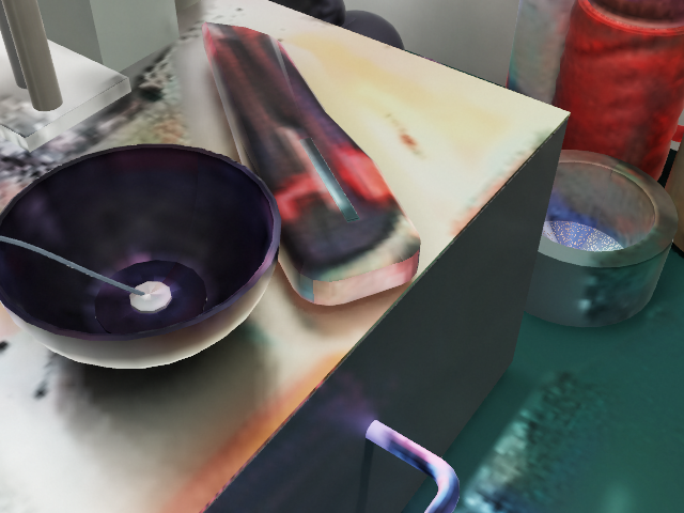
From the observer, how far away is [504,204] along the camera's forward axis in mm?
310

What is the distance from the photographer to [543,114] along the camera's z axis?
329mm

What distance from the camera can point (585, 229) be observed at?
1.722ft

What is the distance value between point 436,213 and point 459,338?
0.068 m

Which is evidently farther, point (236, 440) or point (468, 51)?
point (468, 51)

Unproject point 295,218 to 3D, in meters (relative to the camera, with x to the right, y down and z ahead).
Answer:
(-0.014, -0.012, 0.260)

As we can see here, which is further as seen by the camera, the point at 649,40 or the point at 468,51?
the point at 468,51

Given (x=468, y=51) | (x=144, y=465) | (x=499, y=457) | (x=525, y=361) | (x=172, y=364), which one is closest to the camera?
(x=144, y=465)

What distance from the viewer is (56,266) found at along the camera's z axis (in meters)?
0.249

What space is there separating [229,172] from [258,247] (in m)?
0.025

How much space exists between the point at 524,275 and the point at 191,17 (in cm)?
18.8

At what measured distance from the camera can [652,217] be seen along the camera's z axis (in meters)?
0.471

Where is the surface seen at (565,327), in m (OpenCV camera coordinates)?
(0.123, 0.039, 0.467)

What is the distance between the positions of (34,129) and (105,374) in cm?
11.5

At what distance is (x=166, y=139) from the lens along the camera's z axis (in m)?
0.316

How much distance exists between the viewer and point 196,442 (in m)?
0.221

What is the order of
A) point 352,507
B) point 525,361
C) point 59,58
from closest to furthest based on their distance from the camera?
point 352,507, point 59,58, point 525,361

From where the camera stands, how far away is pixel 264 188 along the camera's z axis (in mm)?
243

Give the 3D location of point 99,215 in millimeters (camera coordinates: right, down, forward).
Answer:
(-74, -13, 260)

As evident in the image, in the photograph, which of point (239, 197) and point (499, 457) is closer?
point (239, 197)

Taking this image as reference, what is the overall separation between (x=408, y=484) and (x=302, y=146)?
16.2 centimetres

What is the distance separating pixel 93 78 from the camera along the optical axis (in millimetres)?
332

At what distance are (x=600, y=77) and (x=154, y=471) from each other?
37.3 cm
